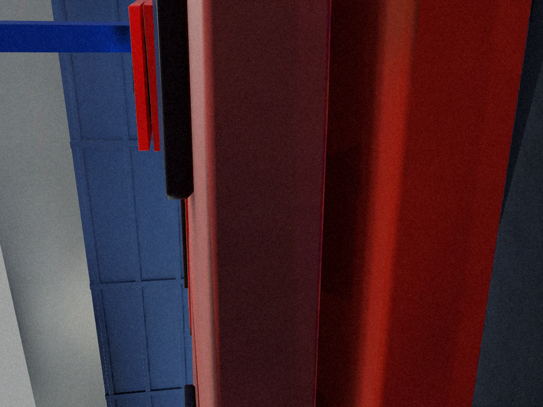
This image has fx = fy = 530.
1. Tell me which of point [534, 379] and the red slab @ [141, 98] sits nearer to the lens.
red slab @ [141, 98]
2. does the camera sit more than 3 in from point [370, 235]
yes
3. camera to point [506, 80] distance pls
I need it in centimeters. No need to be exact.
8
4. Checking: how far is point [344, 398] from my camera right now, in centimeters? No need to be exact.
12
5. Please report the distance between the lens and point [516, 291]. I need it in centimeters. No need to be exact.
139
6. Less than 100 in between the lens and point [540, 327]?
yes
